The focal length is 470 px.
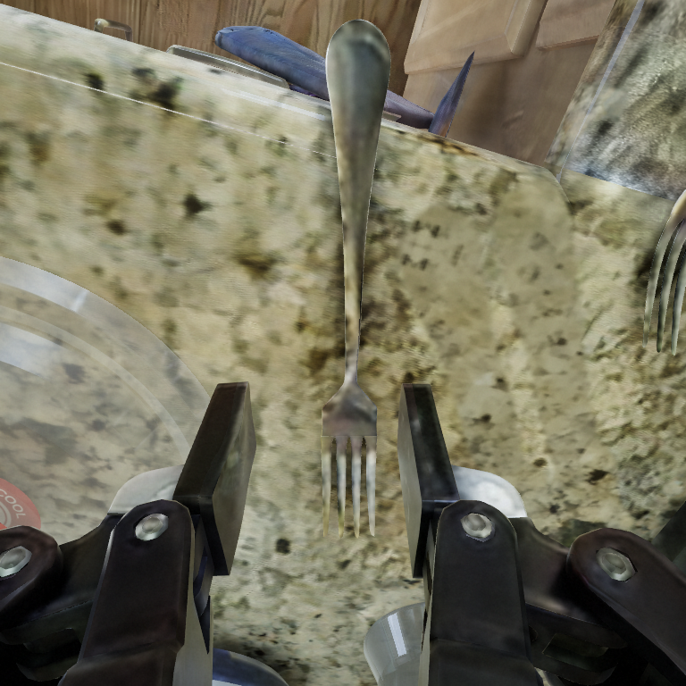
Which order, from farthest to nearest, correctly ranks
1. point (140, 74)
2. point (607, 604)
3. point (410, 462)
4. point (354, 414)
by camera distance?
1. point (354, 414)
2. point (140, 74)
3. point (410, 462)
4. point (607, 604)

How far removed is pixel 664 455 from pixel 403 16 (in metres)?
0.954

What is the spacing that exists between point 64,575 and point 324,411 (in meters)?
0.146

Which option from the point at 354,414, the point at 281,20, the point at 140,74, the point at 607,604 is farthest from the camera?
the point at 281,20

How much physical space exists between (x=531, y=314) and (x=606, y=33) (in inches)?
3.97

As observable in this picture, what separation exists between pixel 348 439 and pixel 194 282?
0.101 m

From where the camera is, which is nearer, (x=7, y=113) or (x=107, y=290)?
(x=7, y=113)

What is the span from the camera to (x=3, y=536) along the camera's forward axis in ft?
0.231

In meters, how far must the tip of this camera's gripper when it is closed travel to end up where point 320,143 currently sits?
0.097

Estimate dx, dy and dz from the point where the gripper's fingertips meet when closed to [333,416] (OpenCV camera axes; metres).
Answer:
(0.000, 0.016, 0.097)

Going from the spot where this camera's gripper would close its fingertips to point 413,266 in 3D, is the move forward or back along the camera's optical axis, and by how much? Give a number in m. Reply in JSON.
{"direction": "forward", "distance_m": 0.065}

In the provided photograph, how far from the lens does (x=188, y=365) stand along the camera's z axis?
8.00 inches

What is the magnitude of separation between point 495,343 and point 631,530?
15.1 centimetres

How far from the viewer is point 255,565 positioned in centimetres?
26.7

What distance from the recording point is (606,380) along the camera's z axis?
0.692 ft

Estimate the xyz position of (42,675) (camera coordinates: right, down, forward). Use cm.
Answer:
(-4.5, 5.0, 7.1)

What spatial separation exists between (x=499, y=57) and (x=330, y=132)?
0.968 feet

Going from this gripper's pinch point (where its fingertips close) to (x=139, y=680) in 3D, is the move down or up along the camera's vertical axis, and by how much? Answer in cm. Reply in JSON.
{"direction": "down", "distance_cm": 1.8}

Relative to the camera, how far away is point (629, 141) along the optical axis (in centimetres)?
16.3

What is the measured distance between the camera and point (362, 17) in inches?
35.39

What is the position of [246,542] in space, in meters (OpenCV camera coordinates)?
(-0.053, 0.110, 0.258)

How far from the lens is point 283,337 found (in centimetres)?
19.7

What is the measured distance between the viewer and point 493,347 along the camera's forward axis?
202 millimetres

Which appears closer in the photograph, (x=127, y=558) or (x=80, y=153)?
(x=127, y=558)

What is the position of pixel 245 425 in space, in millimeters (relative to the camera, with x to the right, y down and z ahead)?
(-21, 18, 103)

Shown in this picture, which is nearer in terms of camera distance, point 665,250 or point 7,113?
point 7,113

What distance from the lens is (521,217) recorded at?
17.5cm
